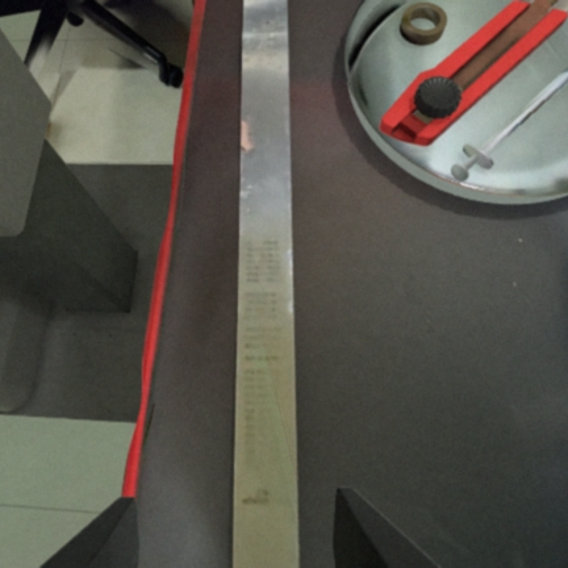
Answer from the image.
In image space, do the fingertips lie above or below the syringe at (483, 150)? In the frame, the fingertips are below the syringe at (483, 150).
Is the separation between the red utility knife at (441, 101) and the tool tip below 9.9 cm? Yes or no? no
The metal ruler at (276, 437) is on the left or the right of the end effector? Right, as far as I can tell.
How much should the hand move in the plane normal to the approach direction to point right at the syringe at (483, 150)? You'd move 11.8 cm right and 6.8 cm up.
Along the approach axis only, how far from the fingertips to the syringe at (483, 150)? Something like 15.9 cm.
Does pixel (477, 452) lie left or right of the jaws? Right.
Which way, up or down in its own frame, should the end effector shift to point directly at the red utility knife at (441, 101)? It's up in the gripper's frame.
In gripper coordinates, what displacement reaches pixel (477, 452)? It's 9.9 cm right, 5.3 cm down and 9.0 cm forward in the gripper's frame.
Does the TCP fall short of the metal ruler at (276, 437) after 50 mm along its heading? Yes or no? yes
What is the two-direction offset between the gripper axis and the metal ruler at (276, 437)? You'd move 1.5 cm right and 4.9 cm down.
